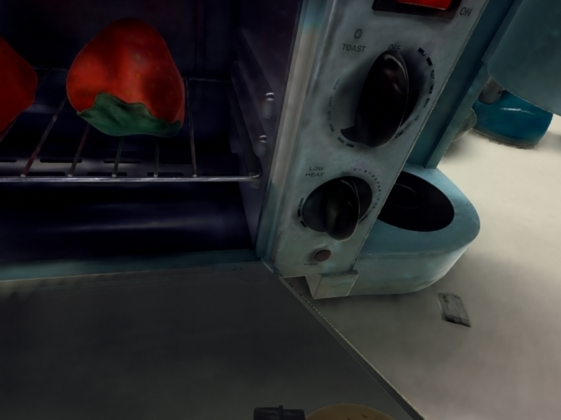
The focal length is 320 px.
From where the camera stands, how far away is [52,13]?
0.205 meters

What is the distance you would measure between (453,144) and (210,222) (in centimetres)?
39.1

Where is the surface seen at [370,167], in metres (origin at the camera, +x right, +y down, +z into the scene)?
(0.042, -0.020, 0.157)

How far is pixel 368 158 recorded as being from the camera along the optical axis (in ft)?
0.500

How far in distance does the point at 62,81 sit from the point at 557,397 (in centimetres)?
39.2

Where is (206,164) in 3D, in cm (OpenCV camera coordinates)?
(-5.4, -3.3, 23.6)

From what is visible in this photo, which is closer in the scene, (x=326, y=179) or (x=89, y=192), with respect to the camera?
(x=326, y=179)

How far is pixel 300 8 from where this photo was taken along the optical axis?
0.384ft

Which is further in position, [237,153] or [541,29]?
[237,153]

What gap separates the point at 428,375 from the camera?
0.661 ft

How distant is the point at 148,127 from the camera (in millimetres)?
151

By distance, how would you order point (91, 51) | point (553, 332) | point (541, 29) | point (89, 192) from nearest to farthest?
point (91, 51), point (541, 29), point (89, 192), point (553, 332)

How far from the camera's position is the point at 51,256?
7.02 inches

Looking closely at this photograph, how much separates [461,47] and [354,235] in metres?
0.102

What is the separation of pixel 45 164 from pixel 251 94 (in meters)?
0.142

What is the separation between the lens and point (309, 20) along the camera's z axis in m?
0.115

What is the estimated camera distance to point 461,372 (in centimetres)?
20.7

